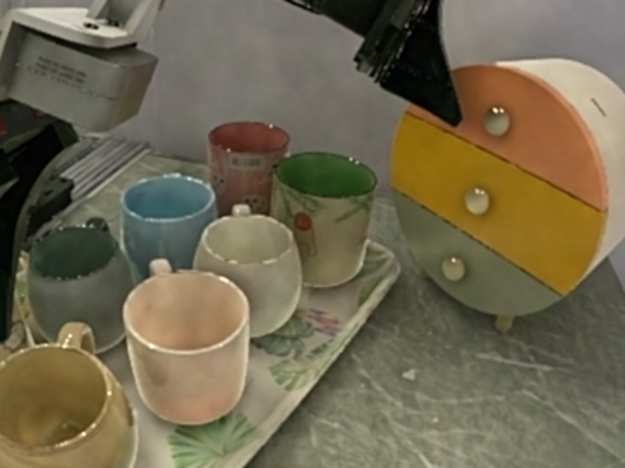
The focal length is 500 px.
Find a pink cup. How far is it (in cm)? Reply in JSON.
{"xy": [207, 314], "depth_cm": 39.3}
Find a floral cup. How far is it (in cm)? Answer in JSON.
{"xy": [308, 189], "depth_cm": 55.4}
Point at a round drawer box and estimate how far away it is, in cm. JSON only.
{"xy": [489, 186], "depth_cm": 41.9}
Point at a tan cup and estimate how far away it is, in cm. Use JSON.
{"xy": [38, 391], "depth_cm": 31.9}
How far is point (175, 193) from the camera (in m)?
0.527
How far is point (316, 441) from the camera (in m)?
0.352
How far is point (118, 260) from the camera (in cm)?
39.2
